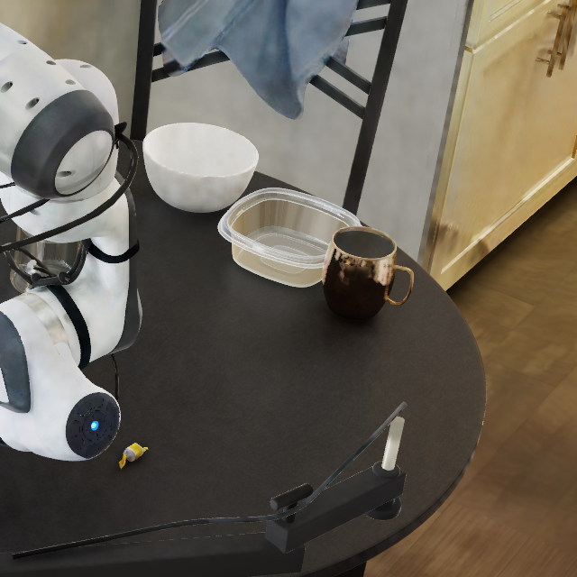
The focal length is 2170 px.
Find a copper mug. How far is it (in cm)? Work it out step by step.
Position in the image: (354, 261)
Edge pixels: (322, 273), (413, 273)
Size in the image = 413 - 322 = 91 px
Actual size ≈ 11.9 cm
Distance = focal length · actual size / size in the image = 2170 · 11.9 / 91 = 283.8 cm
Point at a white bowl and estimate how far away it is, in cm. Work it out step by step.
Position in the image: (196, 171)
Edge pixels: (145, 167), (255, 167)
Size in the image = 255 - 145 = 110 px
Actual size ≈ 15.2 cm
Distance = focal length · actual size / size in the image = 2170 · 15.2 / 110 = 299.9 cm
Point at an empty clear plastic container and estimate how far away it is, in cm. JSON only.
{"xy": [247, 223], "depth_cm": 297.3}
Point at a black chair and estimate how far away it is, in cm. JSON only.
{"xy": [394, 13], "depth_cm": 362.2}
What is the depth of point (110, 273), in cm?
224.7
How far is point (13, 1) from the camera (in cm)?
365.8
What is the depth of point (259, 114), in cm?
406.1
